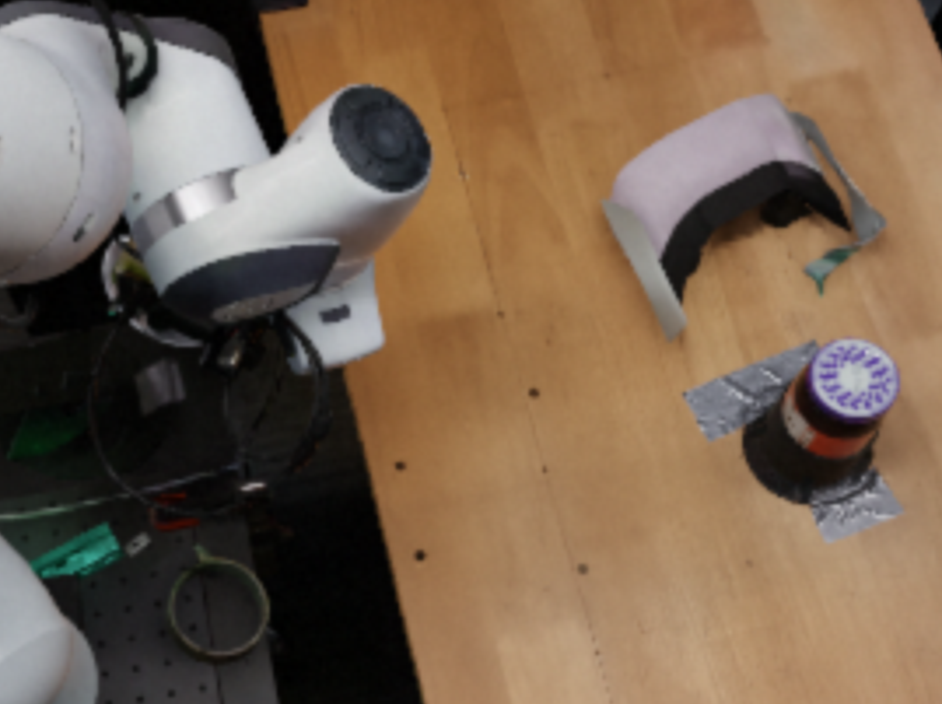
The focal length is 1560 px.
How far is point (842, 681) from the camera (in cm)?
122.6
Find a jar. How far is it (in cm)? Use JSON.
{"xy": [821, 432], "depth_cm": 118.8}
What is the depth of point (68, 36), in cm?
75.1
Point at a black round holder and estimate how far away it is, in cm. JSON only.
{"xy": [870, 502], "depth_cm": 127.4}
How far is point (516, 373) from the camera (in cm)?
133.0
